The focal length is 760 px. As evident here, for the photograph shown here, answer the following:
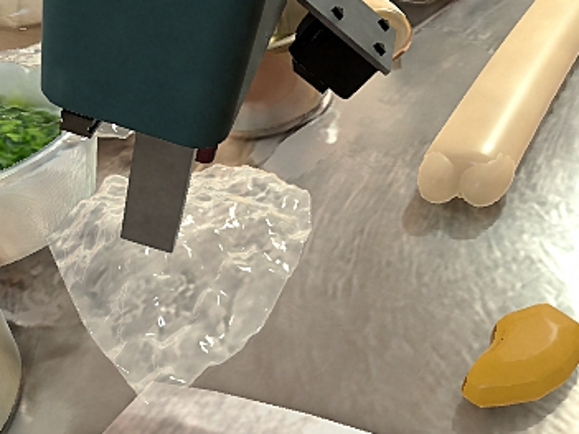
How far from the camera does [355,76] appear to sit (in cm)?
21.9

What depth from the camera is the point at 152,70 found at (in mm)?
154

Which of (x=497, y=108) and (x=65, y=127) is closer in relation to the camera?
(x=65, y=127)

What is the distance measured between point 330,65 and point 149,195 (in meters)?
0.07

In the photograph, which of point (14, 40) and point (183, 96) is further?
point (14, 40)

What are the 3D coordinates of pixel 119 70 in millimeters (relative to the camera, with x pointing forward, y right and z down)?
(156, -35, -30)

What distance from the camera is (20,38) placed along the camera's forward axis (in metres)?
0.58

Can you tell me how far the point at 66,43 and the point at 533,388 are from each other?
0.26m

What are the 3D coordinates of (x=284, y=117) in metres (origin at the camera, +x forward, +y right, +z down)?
(0.558, -0.003, -0.073)

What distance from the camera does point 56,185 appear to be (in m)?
0.47

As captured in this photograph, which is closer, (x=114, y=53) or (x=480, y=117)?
(x=114, y=53)

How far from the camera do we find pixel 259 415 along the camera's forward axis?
0.36 meters

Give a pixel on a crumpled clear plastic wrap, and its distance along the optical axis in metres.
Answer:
(253, 263), 0.432 metres

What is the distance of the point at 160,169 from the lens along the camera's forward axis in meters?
0.23

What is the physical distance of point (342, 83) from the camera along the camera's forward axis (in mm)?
222

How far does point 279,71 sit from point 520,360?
0.906 feet

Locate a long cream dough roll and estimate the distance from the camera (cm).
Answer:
(459, 157), 44.3 cm

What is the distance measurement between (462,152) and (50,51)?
32.3cm

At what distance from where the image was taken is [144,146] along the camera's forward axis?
0.23 meters
